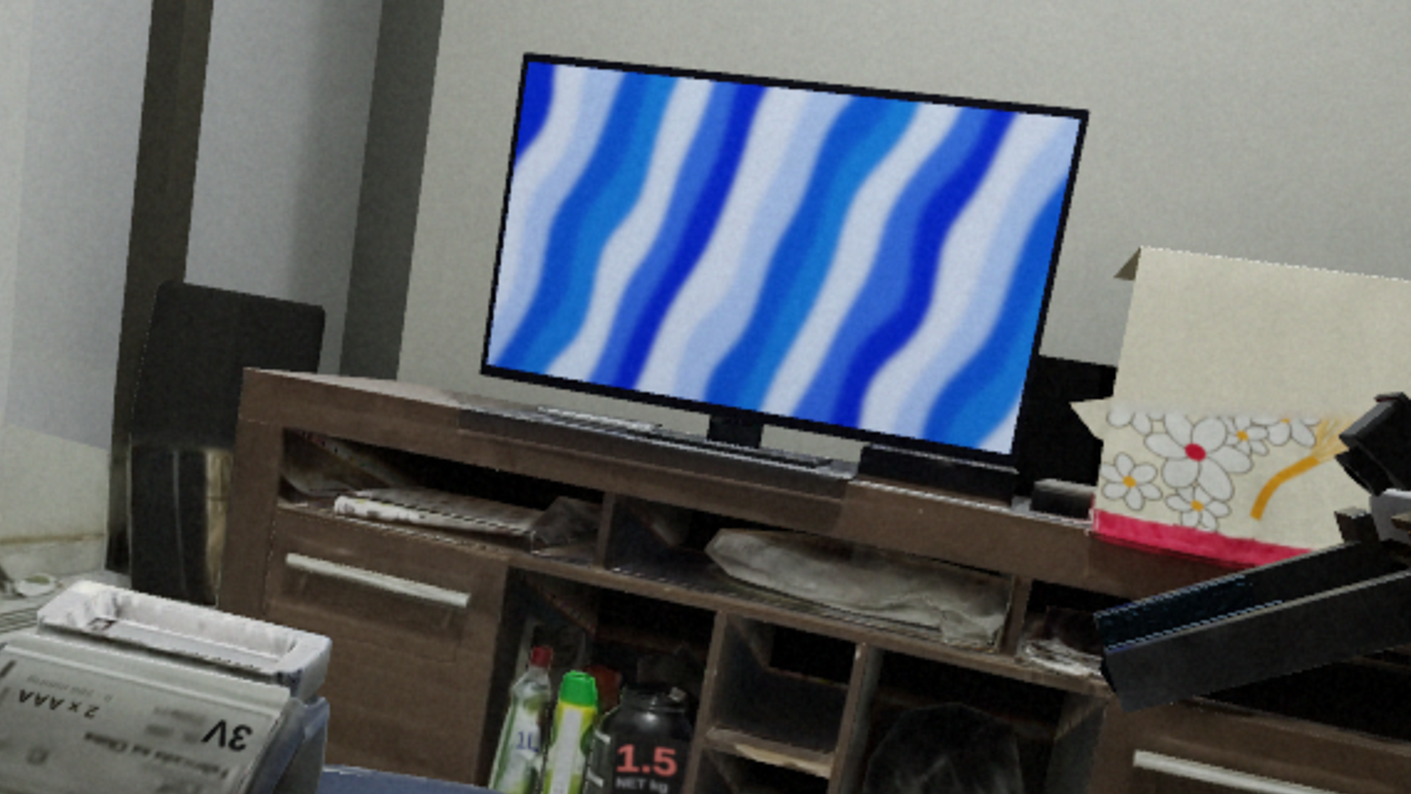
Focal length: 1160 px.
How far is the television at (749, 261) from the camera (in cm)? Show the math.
Physical span ≈ 72.2 cm
Edges: (498, 227), (1048, 302)
Span in the image = √((1048 − 498)² + (302 − 227)²) = 555 px
Depth = focal length × physical span / span in the image = 1160 × 72.2 / 555 = 150.9 cm
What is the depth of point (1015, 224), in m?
1.40
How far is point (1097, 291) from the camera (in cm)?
174.9
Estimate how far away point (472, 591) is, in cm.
153.9
